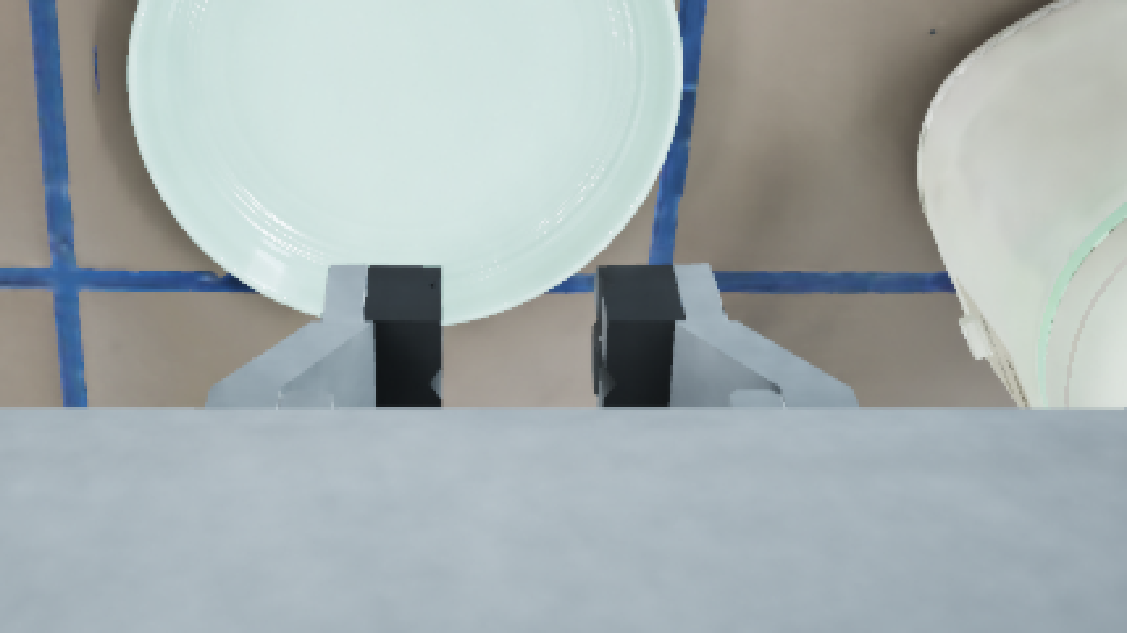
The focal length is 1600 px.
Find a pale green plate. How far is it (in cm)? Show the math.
Pixel: (405, 6)
Edge pixels: (128, 69), (683, 69)
Apparent size = 683 - 128 = 555 px
True size ≈ 19.9 cm
Depth = focal length * true size / apparent size = 1600 * 19.9 / 555 = 57.4 cm
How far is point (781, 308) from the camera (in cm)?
66.0
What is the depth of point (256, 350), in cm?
65.3
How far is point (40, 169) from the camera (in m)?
0.61
